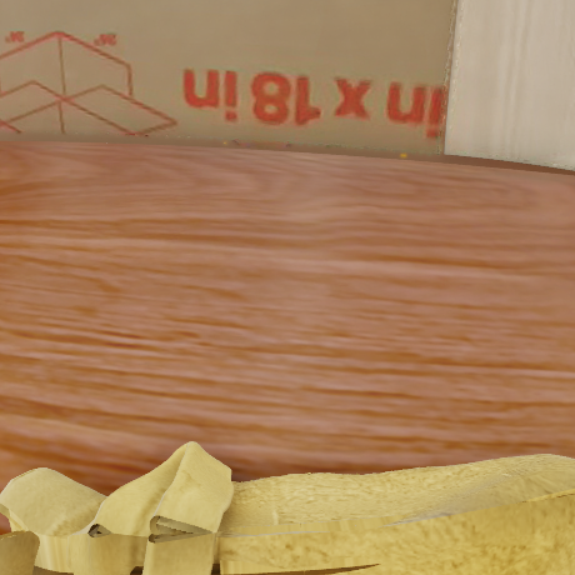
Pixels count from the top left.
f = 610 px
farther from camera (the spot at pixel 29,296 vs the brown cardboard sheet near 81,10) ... brown cardboard sheet near 81,10
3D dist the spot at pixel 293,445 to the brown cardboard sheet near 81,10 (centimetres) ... 28.5
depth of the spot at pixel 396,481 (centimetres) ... 17.5
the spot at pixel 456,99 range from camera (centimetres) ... 33.2
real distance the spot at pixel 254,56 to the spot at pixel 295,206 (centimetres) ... 10.1
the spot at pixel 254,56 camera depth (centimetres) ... 33.6
